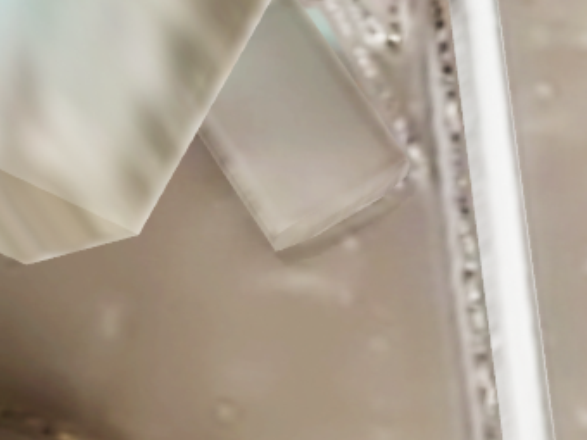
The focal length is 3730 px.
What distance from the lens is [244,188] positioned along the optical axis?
0.520 metres

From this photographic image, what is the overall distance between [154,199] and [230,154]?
243 mm

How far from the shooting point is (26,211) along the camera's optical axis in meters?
0.273

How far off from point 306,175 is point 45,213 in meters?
0.247

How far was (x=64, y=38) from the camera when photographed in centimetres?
26.8

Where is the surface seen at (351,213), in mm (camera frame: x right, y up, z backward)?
(8, 1, -521)

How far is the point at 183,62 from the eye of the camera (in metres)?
0.274

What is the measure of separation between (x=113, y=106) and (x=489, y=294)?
0.242 metres

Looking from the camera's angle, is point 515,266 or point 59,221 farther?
point 515,266

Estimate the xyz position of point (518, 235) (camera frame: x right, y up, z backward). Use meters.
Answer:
(0.031, -0.002, -0.513)

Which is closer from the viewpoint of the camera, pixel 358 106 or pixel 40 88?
pixel 40 88

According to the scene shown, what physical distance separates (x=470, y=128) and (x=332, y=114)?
0.020m

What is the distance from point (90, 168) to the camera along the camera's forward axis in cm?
27.3

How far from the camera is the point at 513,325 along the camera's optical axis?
0.506 m

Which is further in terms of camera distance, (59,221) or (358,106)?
(358,106)

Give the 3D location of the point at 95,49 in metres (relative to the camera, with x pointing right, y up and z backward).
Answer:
(-0.014, 0.012, -0.269)

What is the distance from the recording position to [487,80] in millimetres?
523

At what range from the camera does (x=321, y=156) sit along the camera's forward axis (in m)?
0.521

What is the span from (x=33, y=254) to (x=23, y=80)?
1.7 cm

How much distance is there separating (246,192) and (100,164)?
0.247 meters

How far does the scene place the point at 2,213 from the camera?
0.273m
